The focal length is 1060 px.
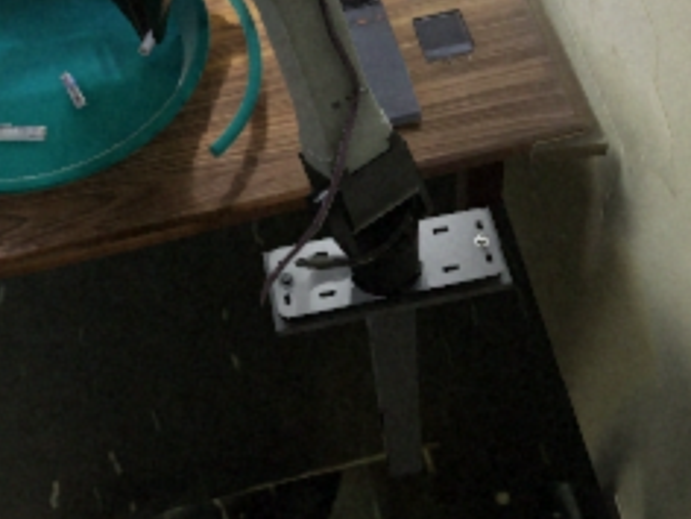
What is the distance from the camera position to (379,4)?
110.8cm

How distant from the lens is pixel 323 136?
0.783m

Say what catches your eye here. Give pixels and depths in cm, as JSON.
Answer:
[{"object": "green basin", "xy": [10, 42], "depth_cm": 112.6}]

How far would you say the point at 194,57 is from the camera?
1038 mm

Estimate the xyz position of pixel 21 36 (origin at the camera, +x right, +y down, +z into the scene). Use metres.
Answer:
(-0.345, -0.238, 1.129)

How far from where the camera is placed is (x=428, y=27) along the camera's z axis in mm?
1098

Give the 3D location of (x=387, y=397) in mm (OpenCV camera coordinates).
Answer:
(45, 147, 1139)

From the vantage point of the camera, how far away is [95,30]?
3.682ft

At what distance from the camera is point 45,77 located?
43.06 inches

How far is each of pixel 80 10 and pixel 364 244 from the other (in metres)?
0.487

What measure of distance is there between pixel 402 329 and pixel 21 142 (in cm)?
41.9

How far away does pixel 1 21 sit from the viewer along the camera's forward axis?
1.144 m

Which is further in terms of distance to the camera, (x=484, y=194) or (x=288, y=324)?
(x=484, y=194)

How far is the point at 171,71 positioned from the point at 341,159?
0.364 m

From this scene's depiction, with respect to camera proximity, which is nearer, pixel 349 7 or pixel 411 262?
pixel 411 262

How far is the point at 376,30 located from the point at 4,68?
39.0 cm

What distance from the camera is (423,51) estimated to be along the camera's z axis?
1078 mm
